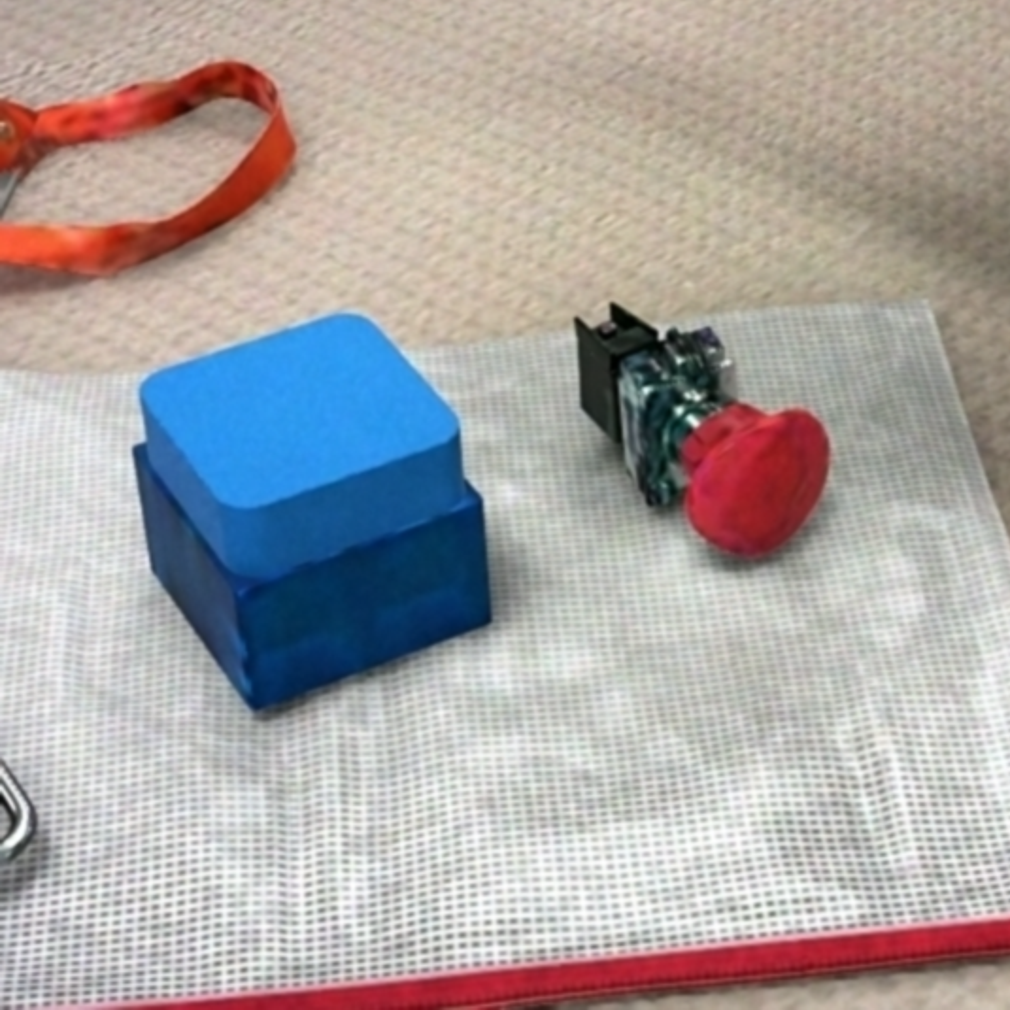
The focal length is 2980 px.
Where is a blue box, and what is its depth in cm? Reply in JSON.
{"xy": [365, 491], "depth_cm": 66.8}
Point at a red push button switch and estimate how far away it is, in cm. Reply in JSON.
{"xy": [682, 380], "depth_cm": 73.2}
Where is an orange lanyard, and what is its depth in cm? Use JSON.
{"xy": [127, 104], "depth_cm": 90.8}
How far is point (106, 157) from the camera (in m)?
0.898
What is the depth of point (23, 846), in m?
0.641
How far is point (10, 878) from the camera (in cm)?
64.8
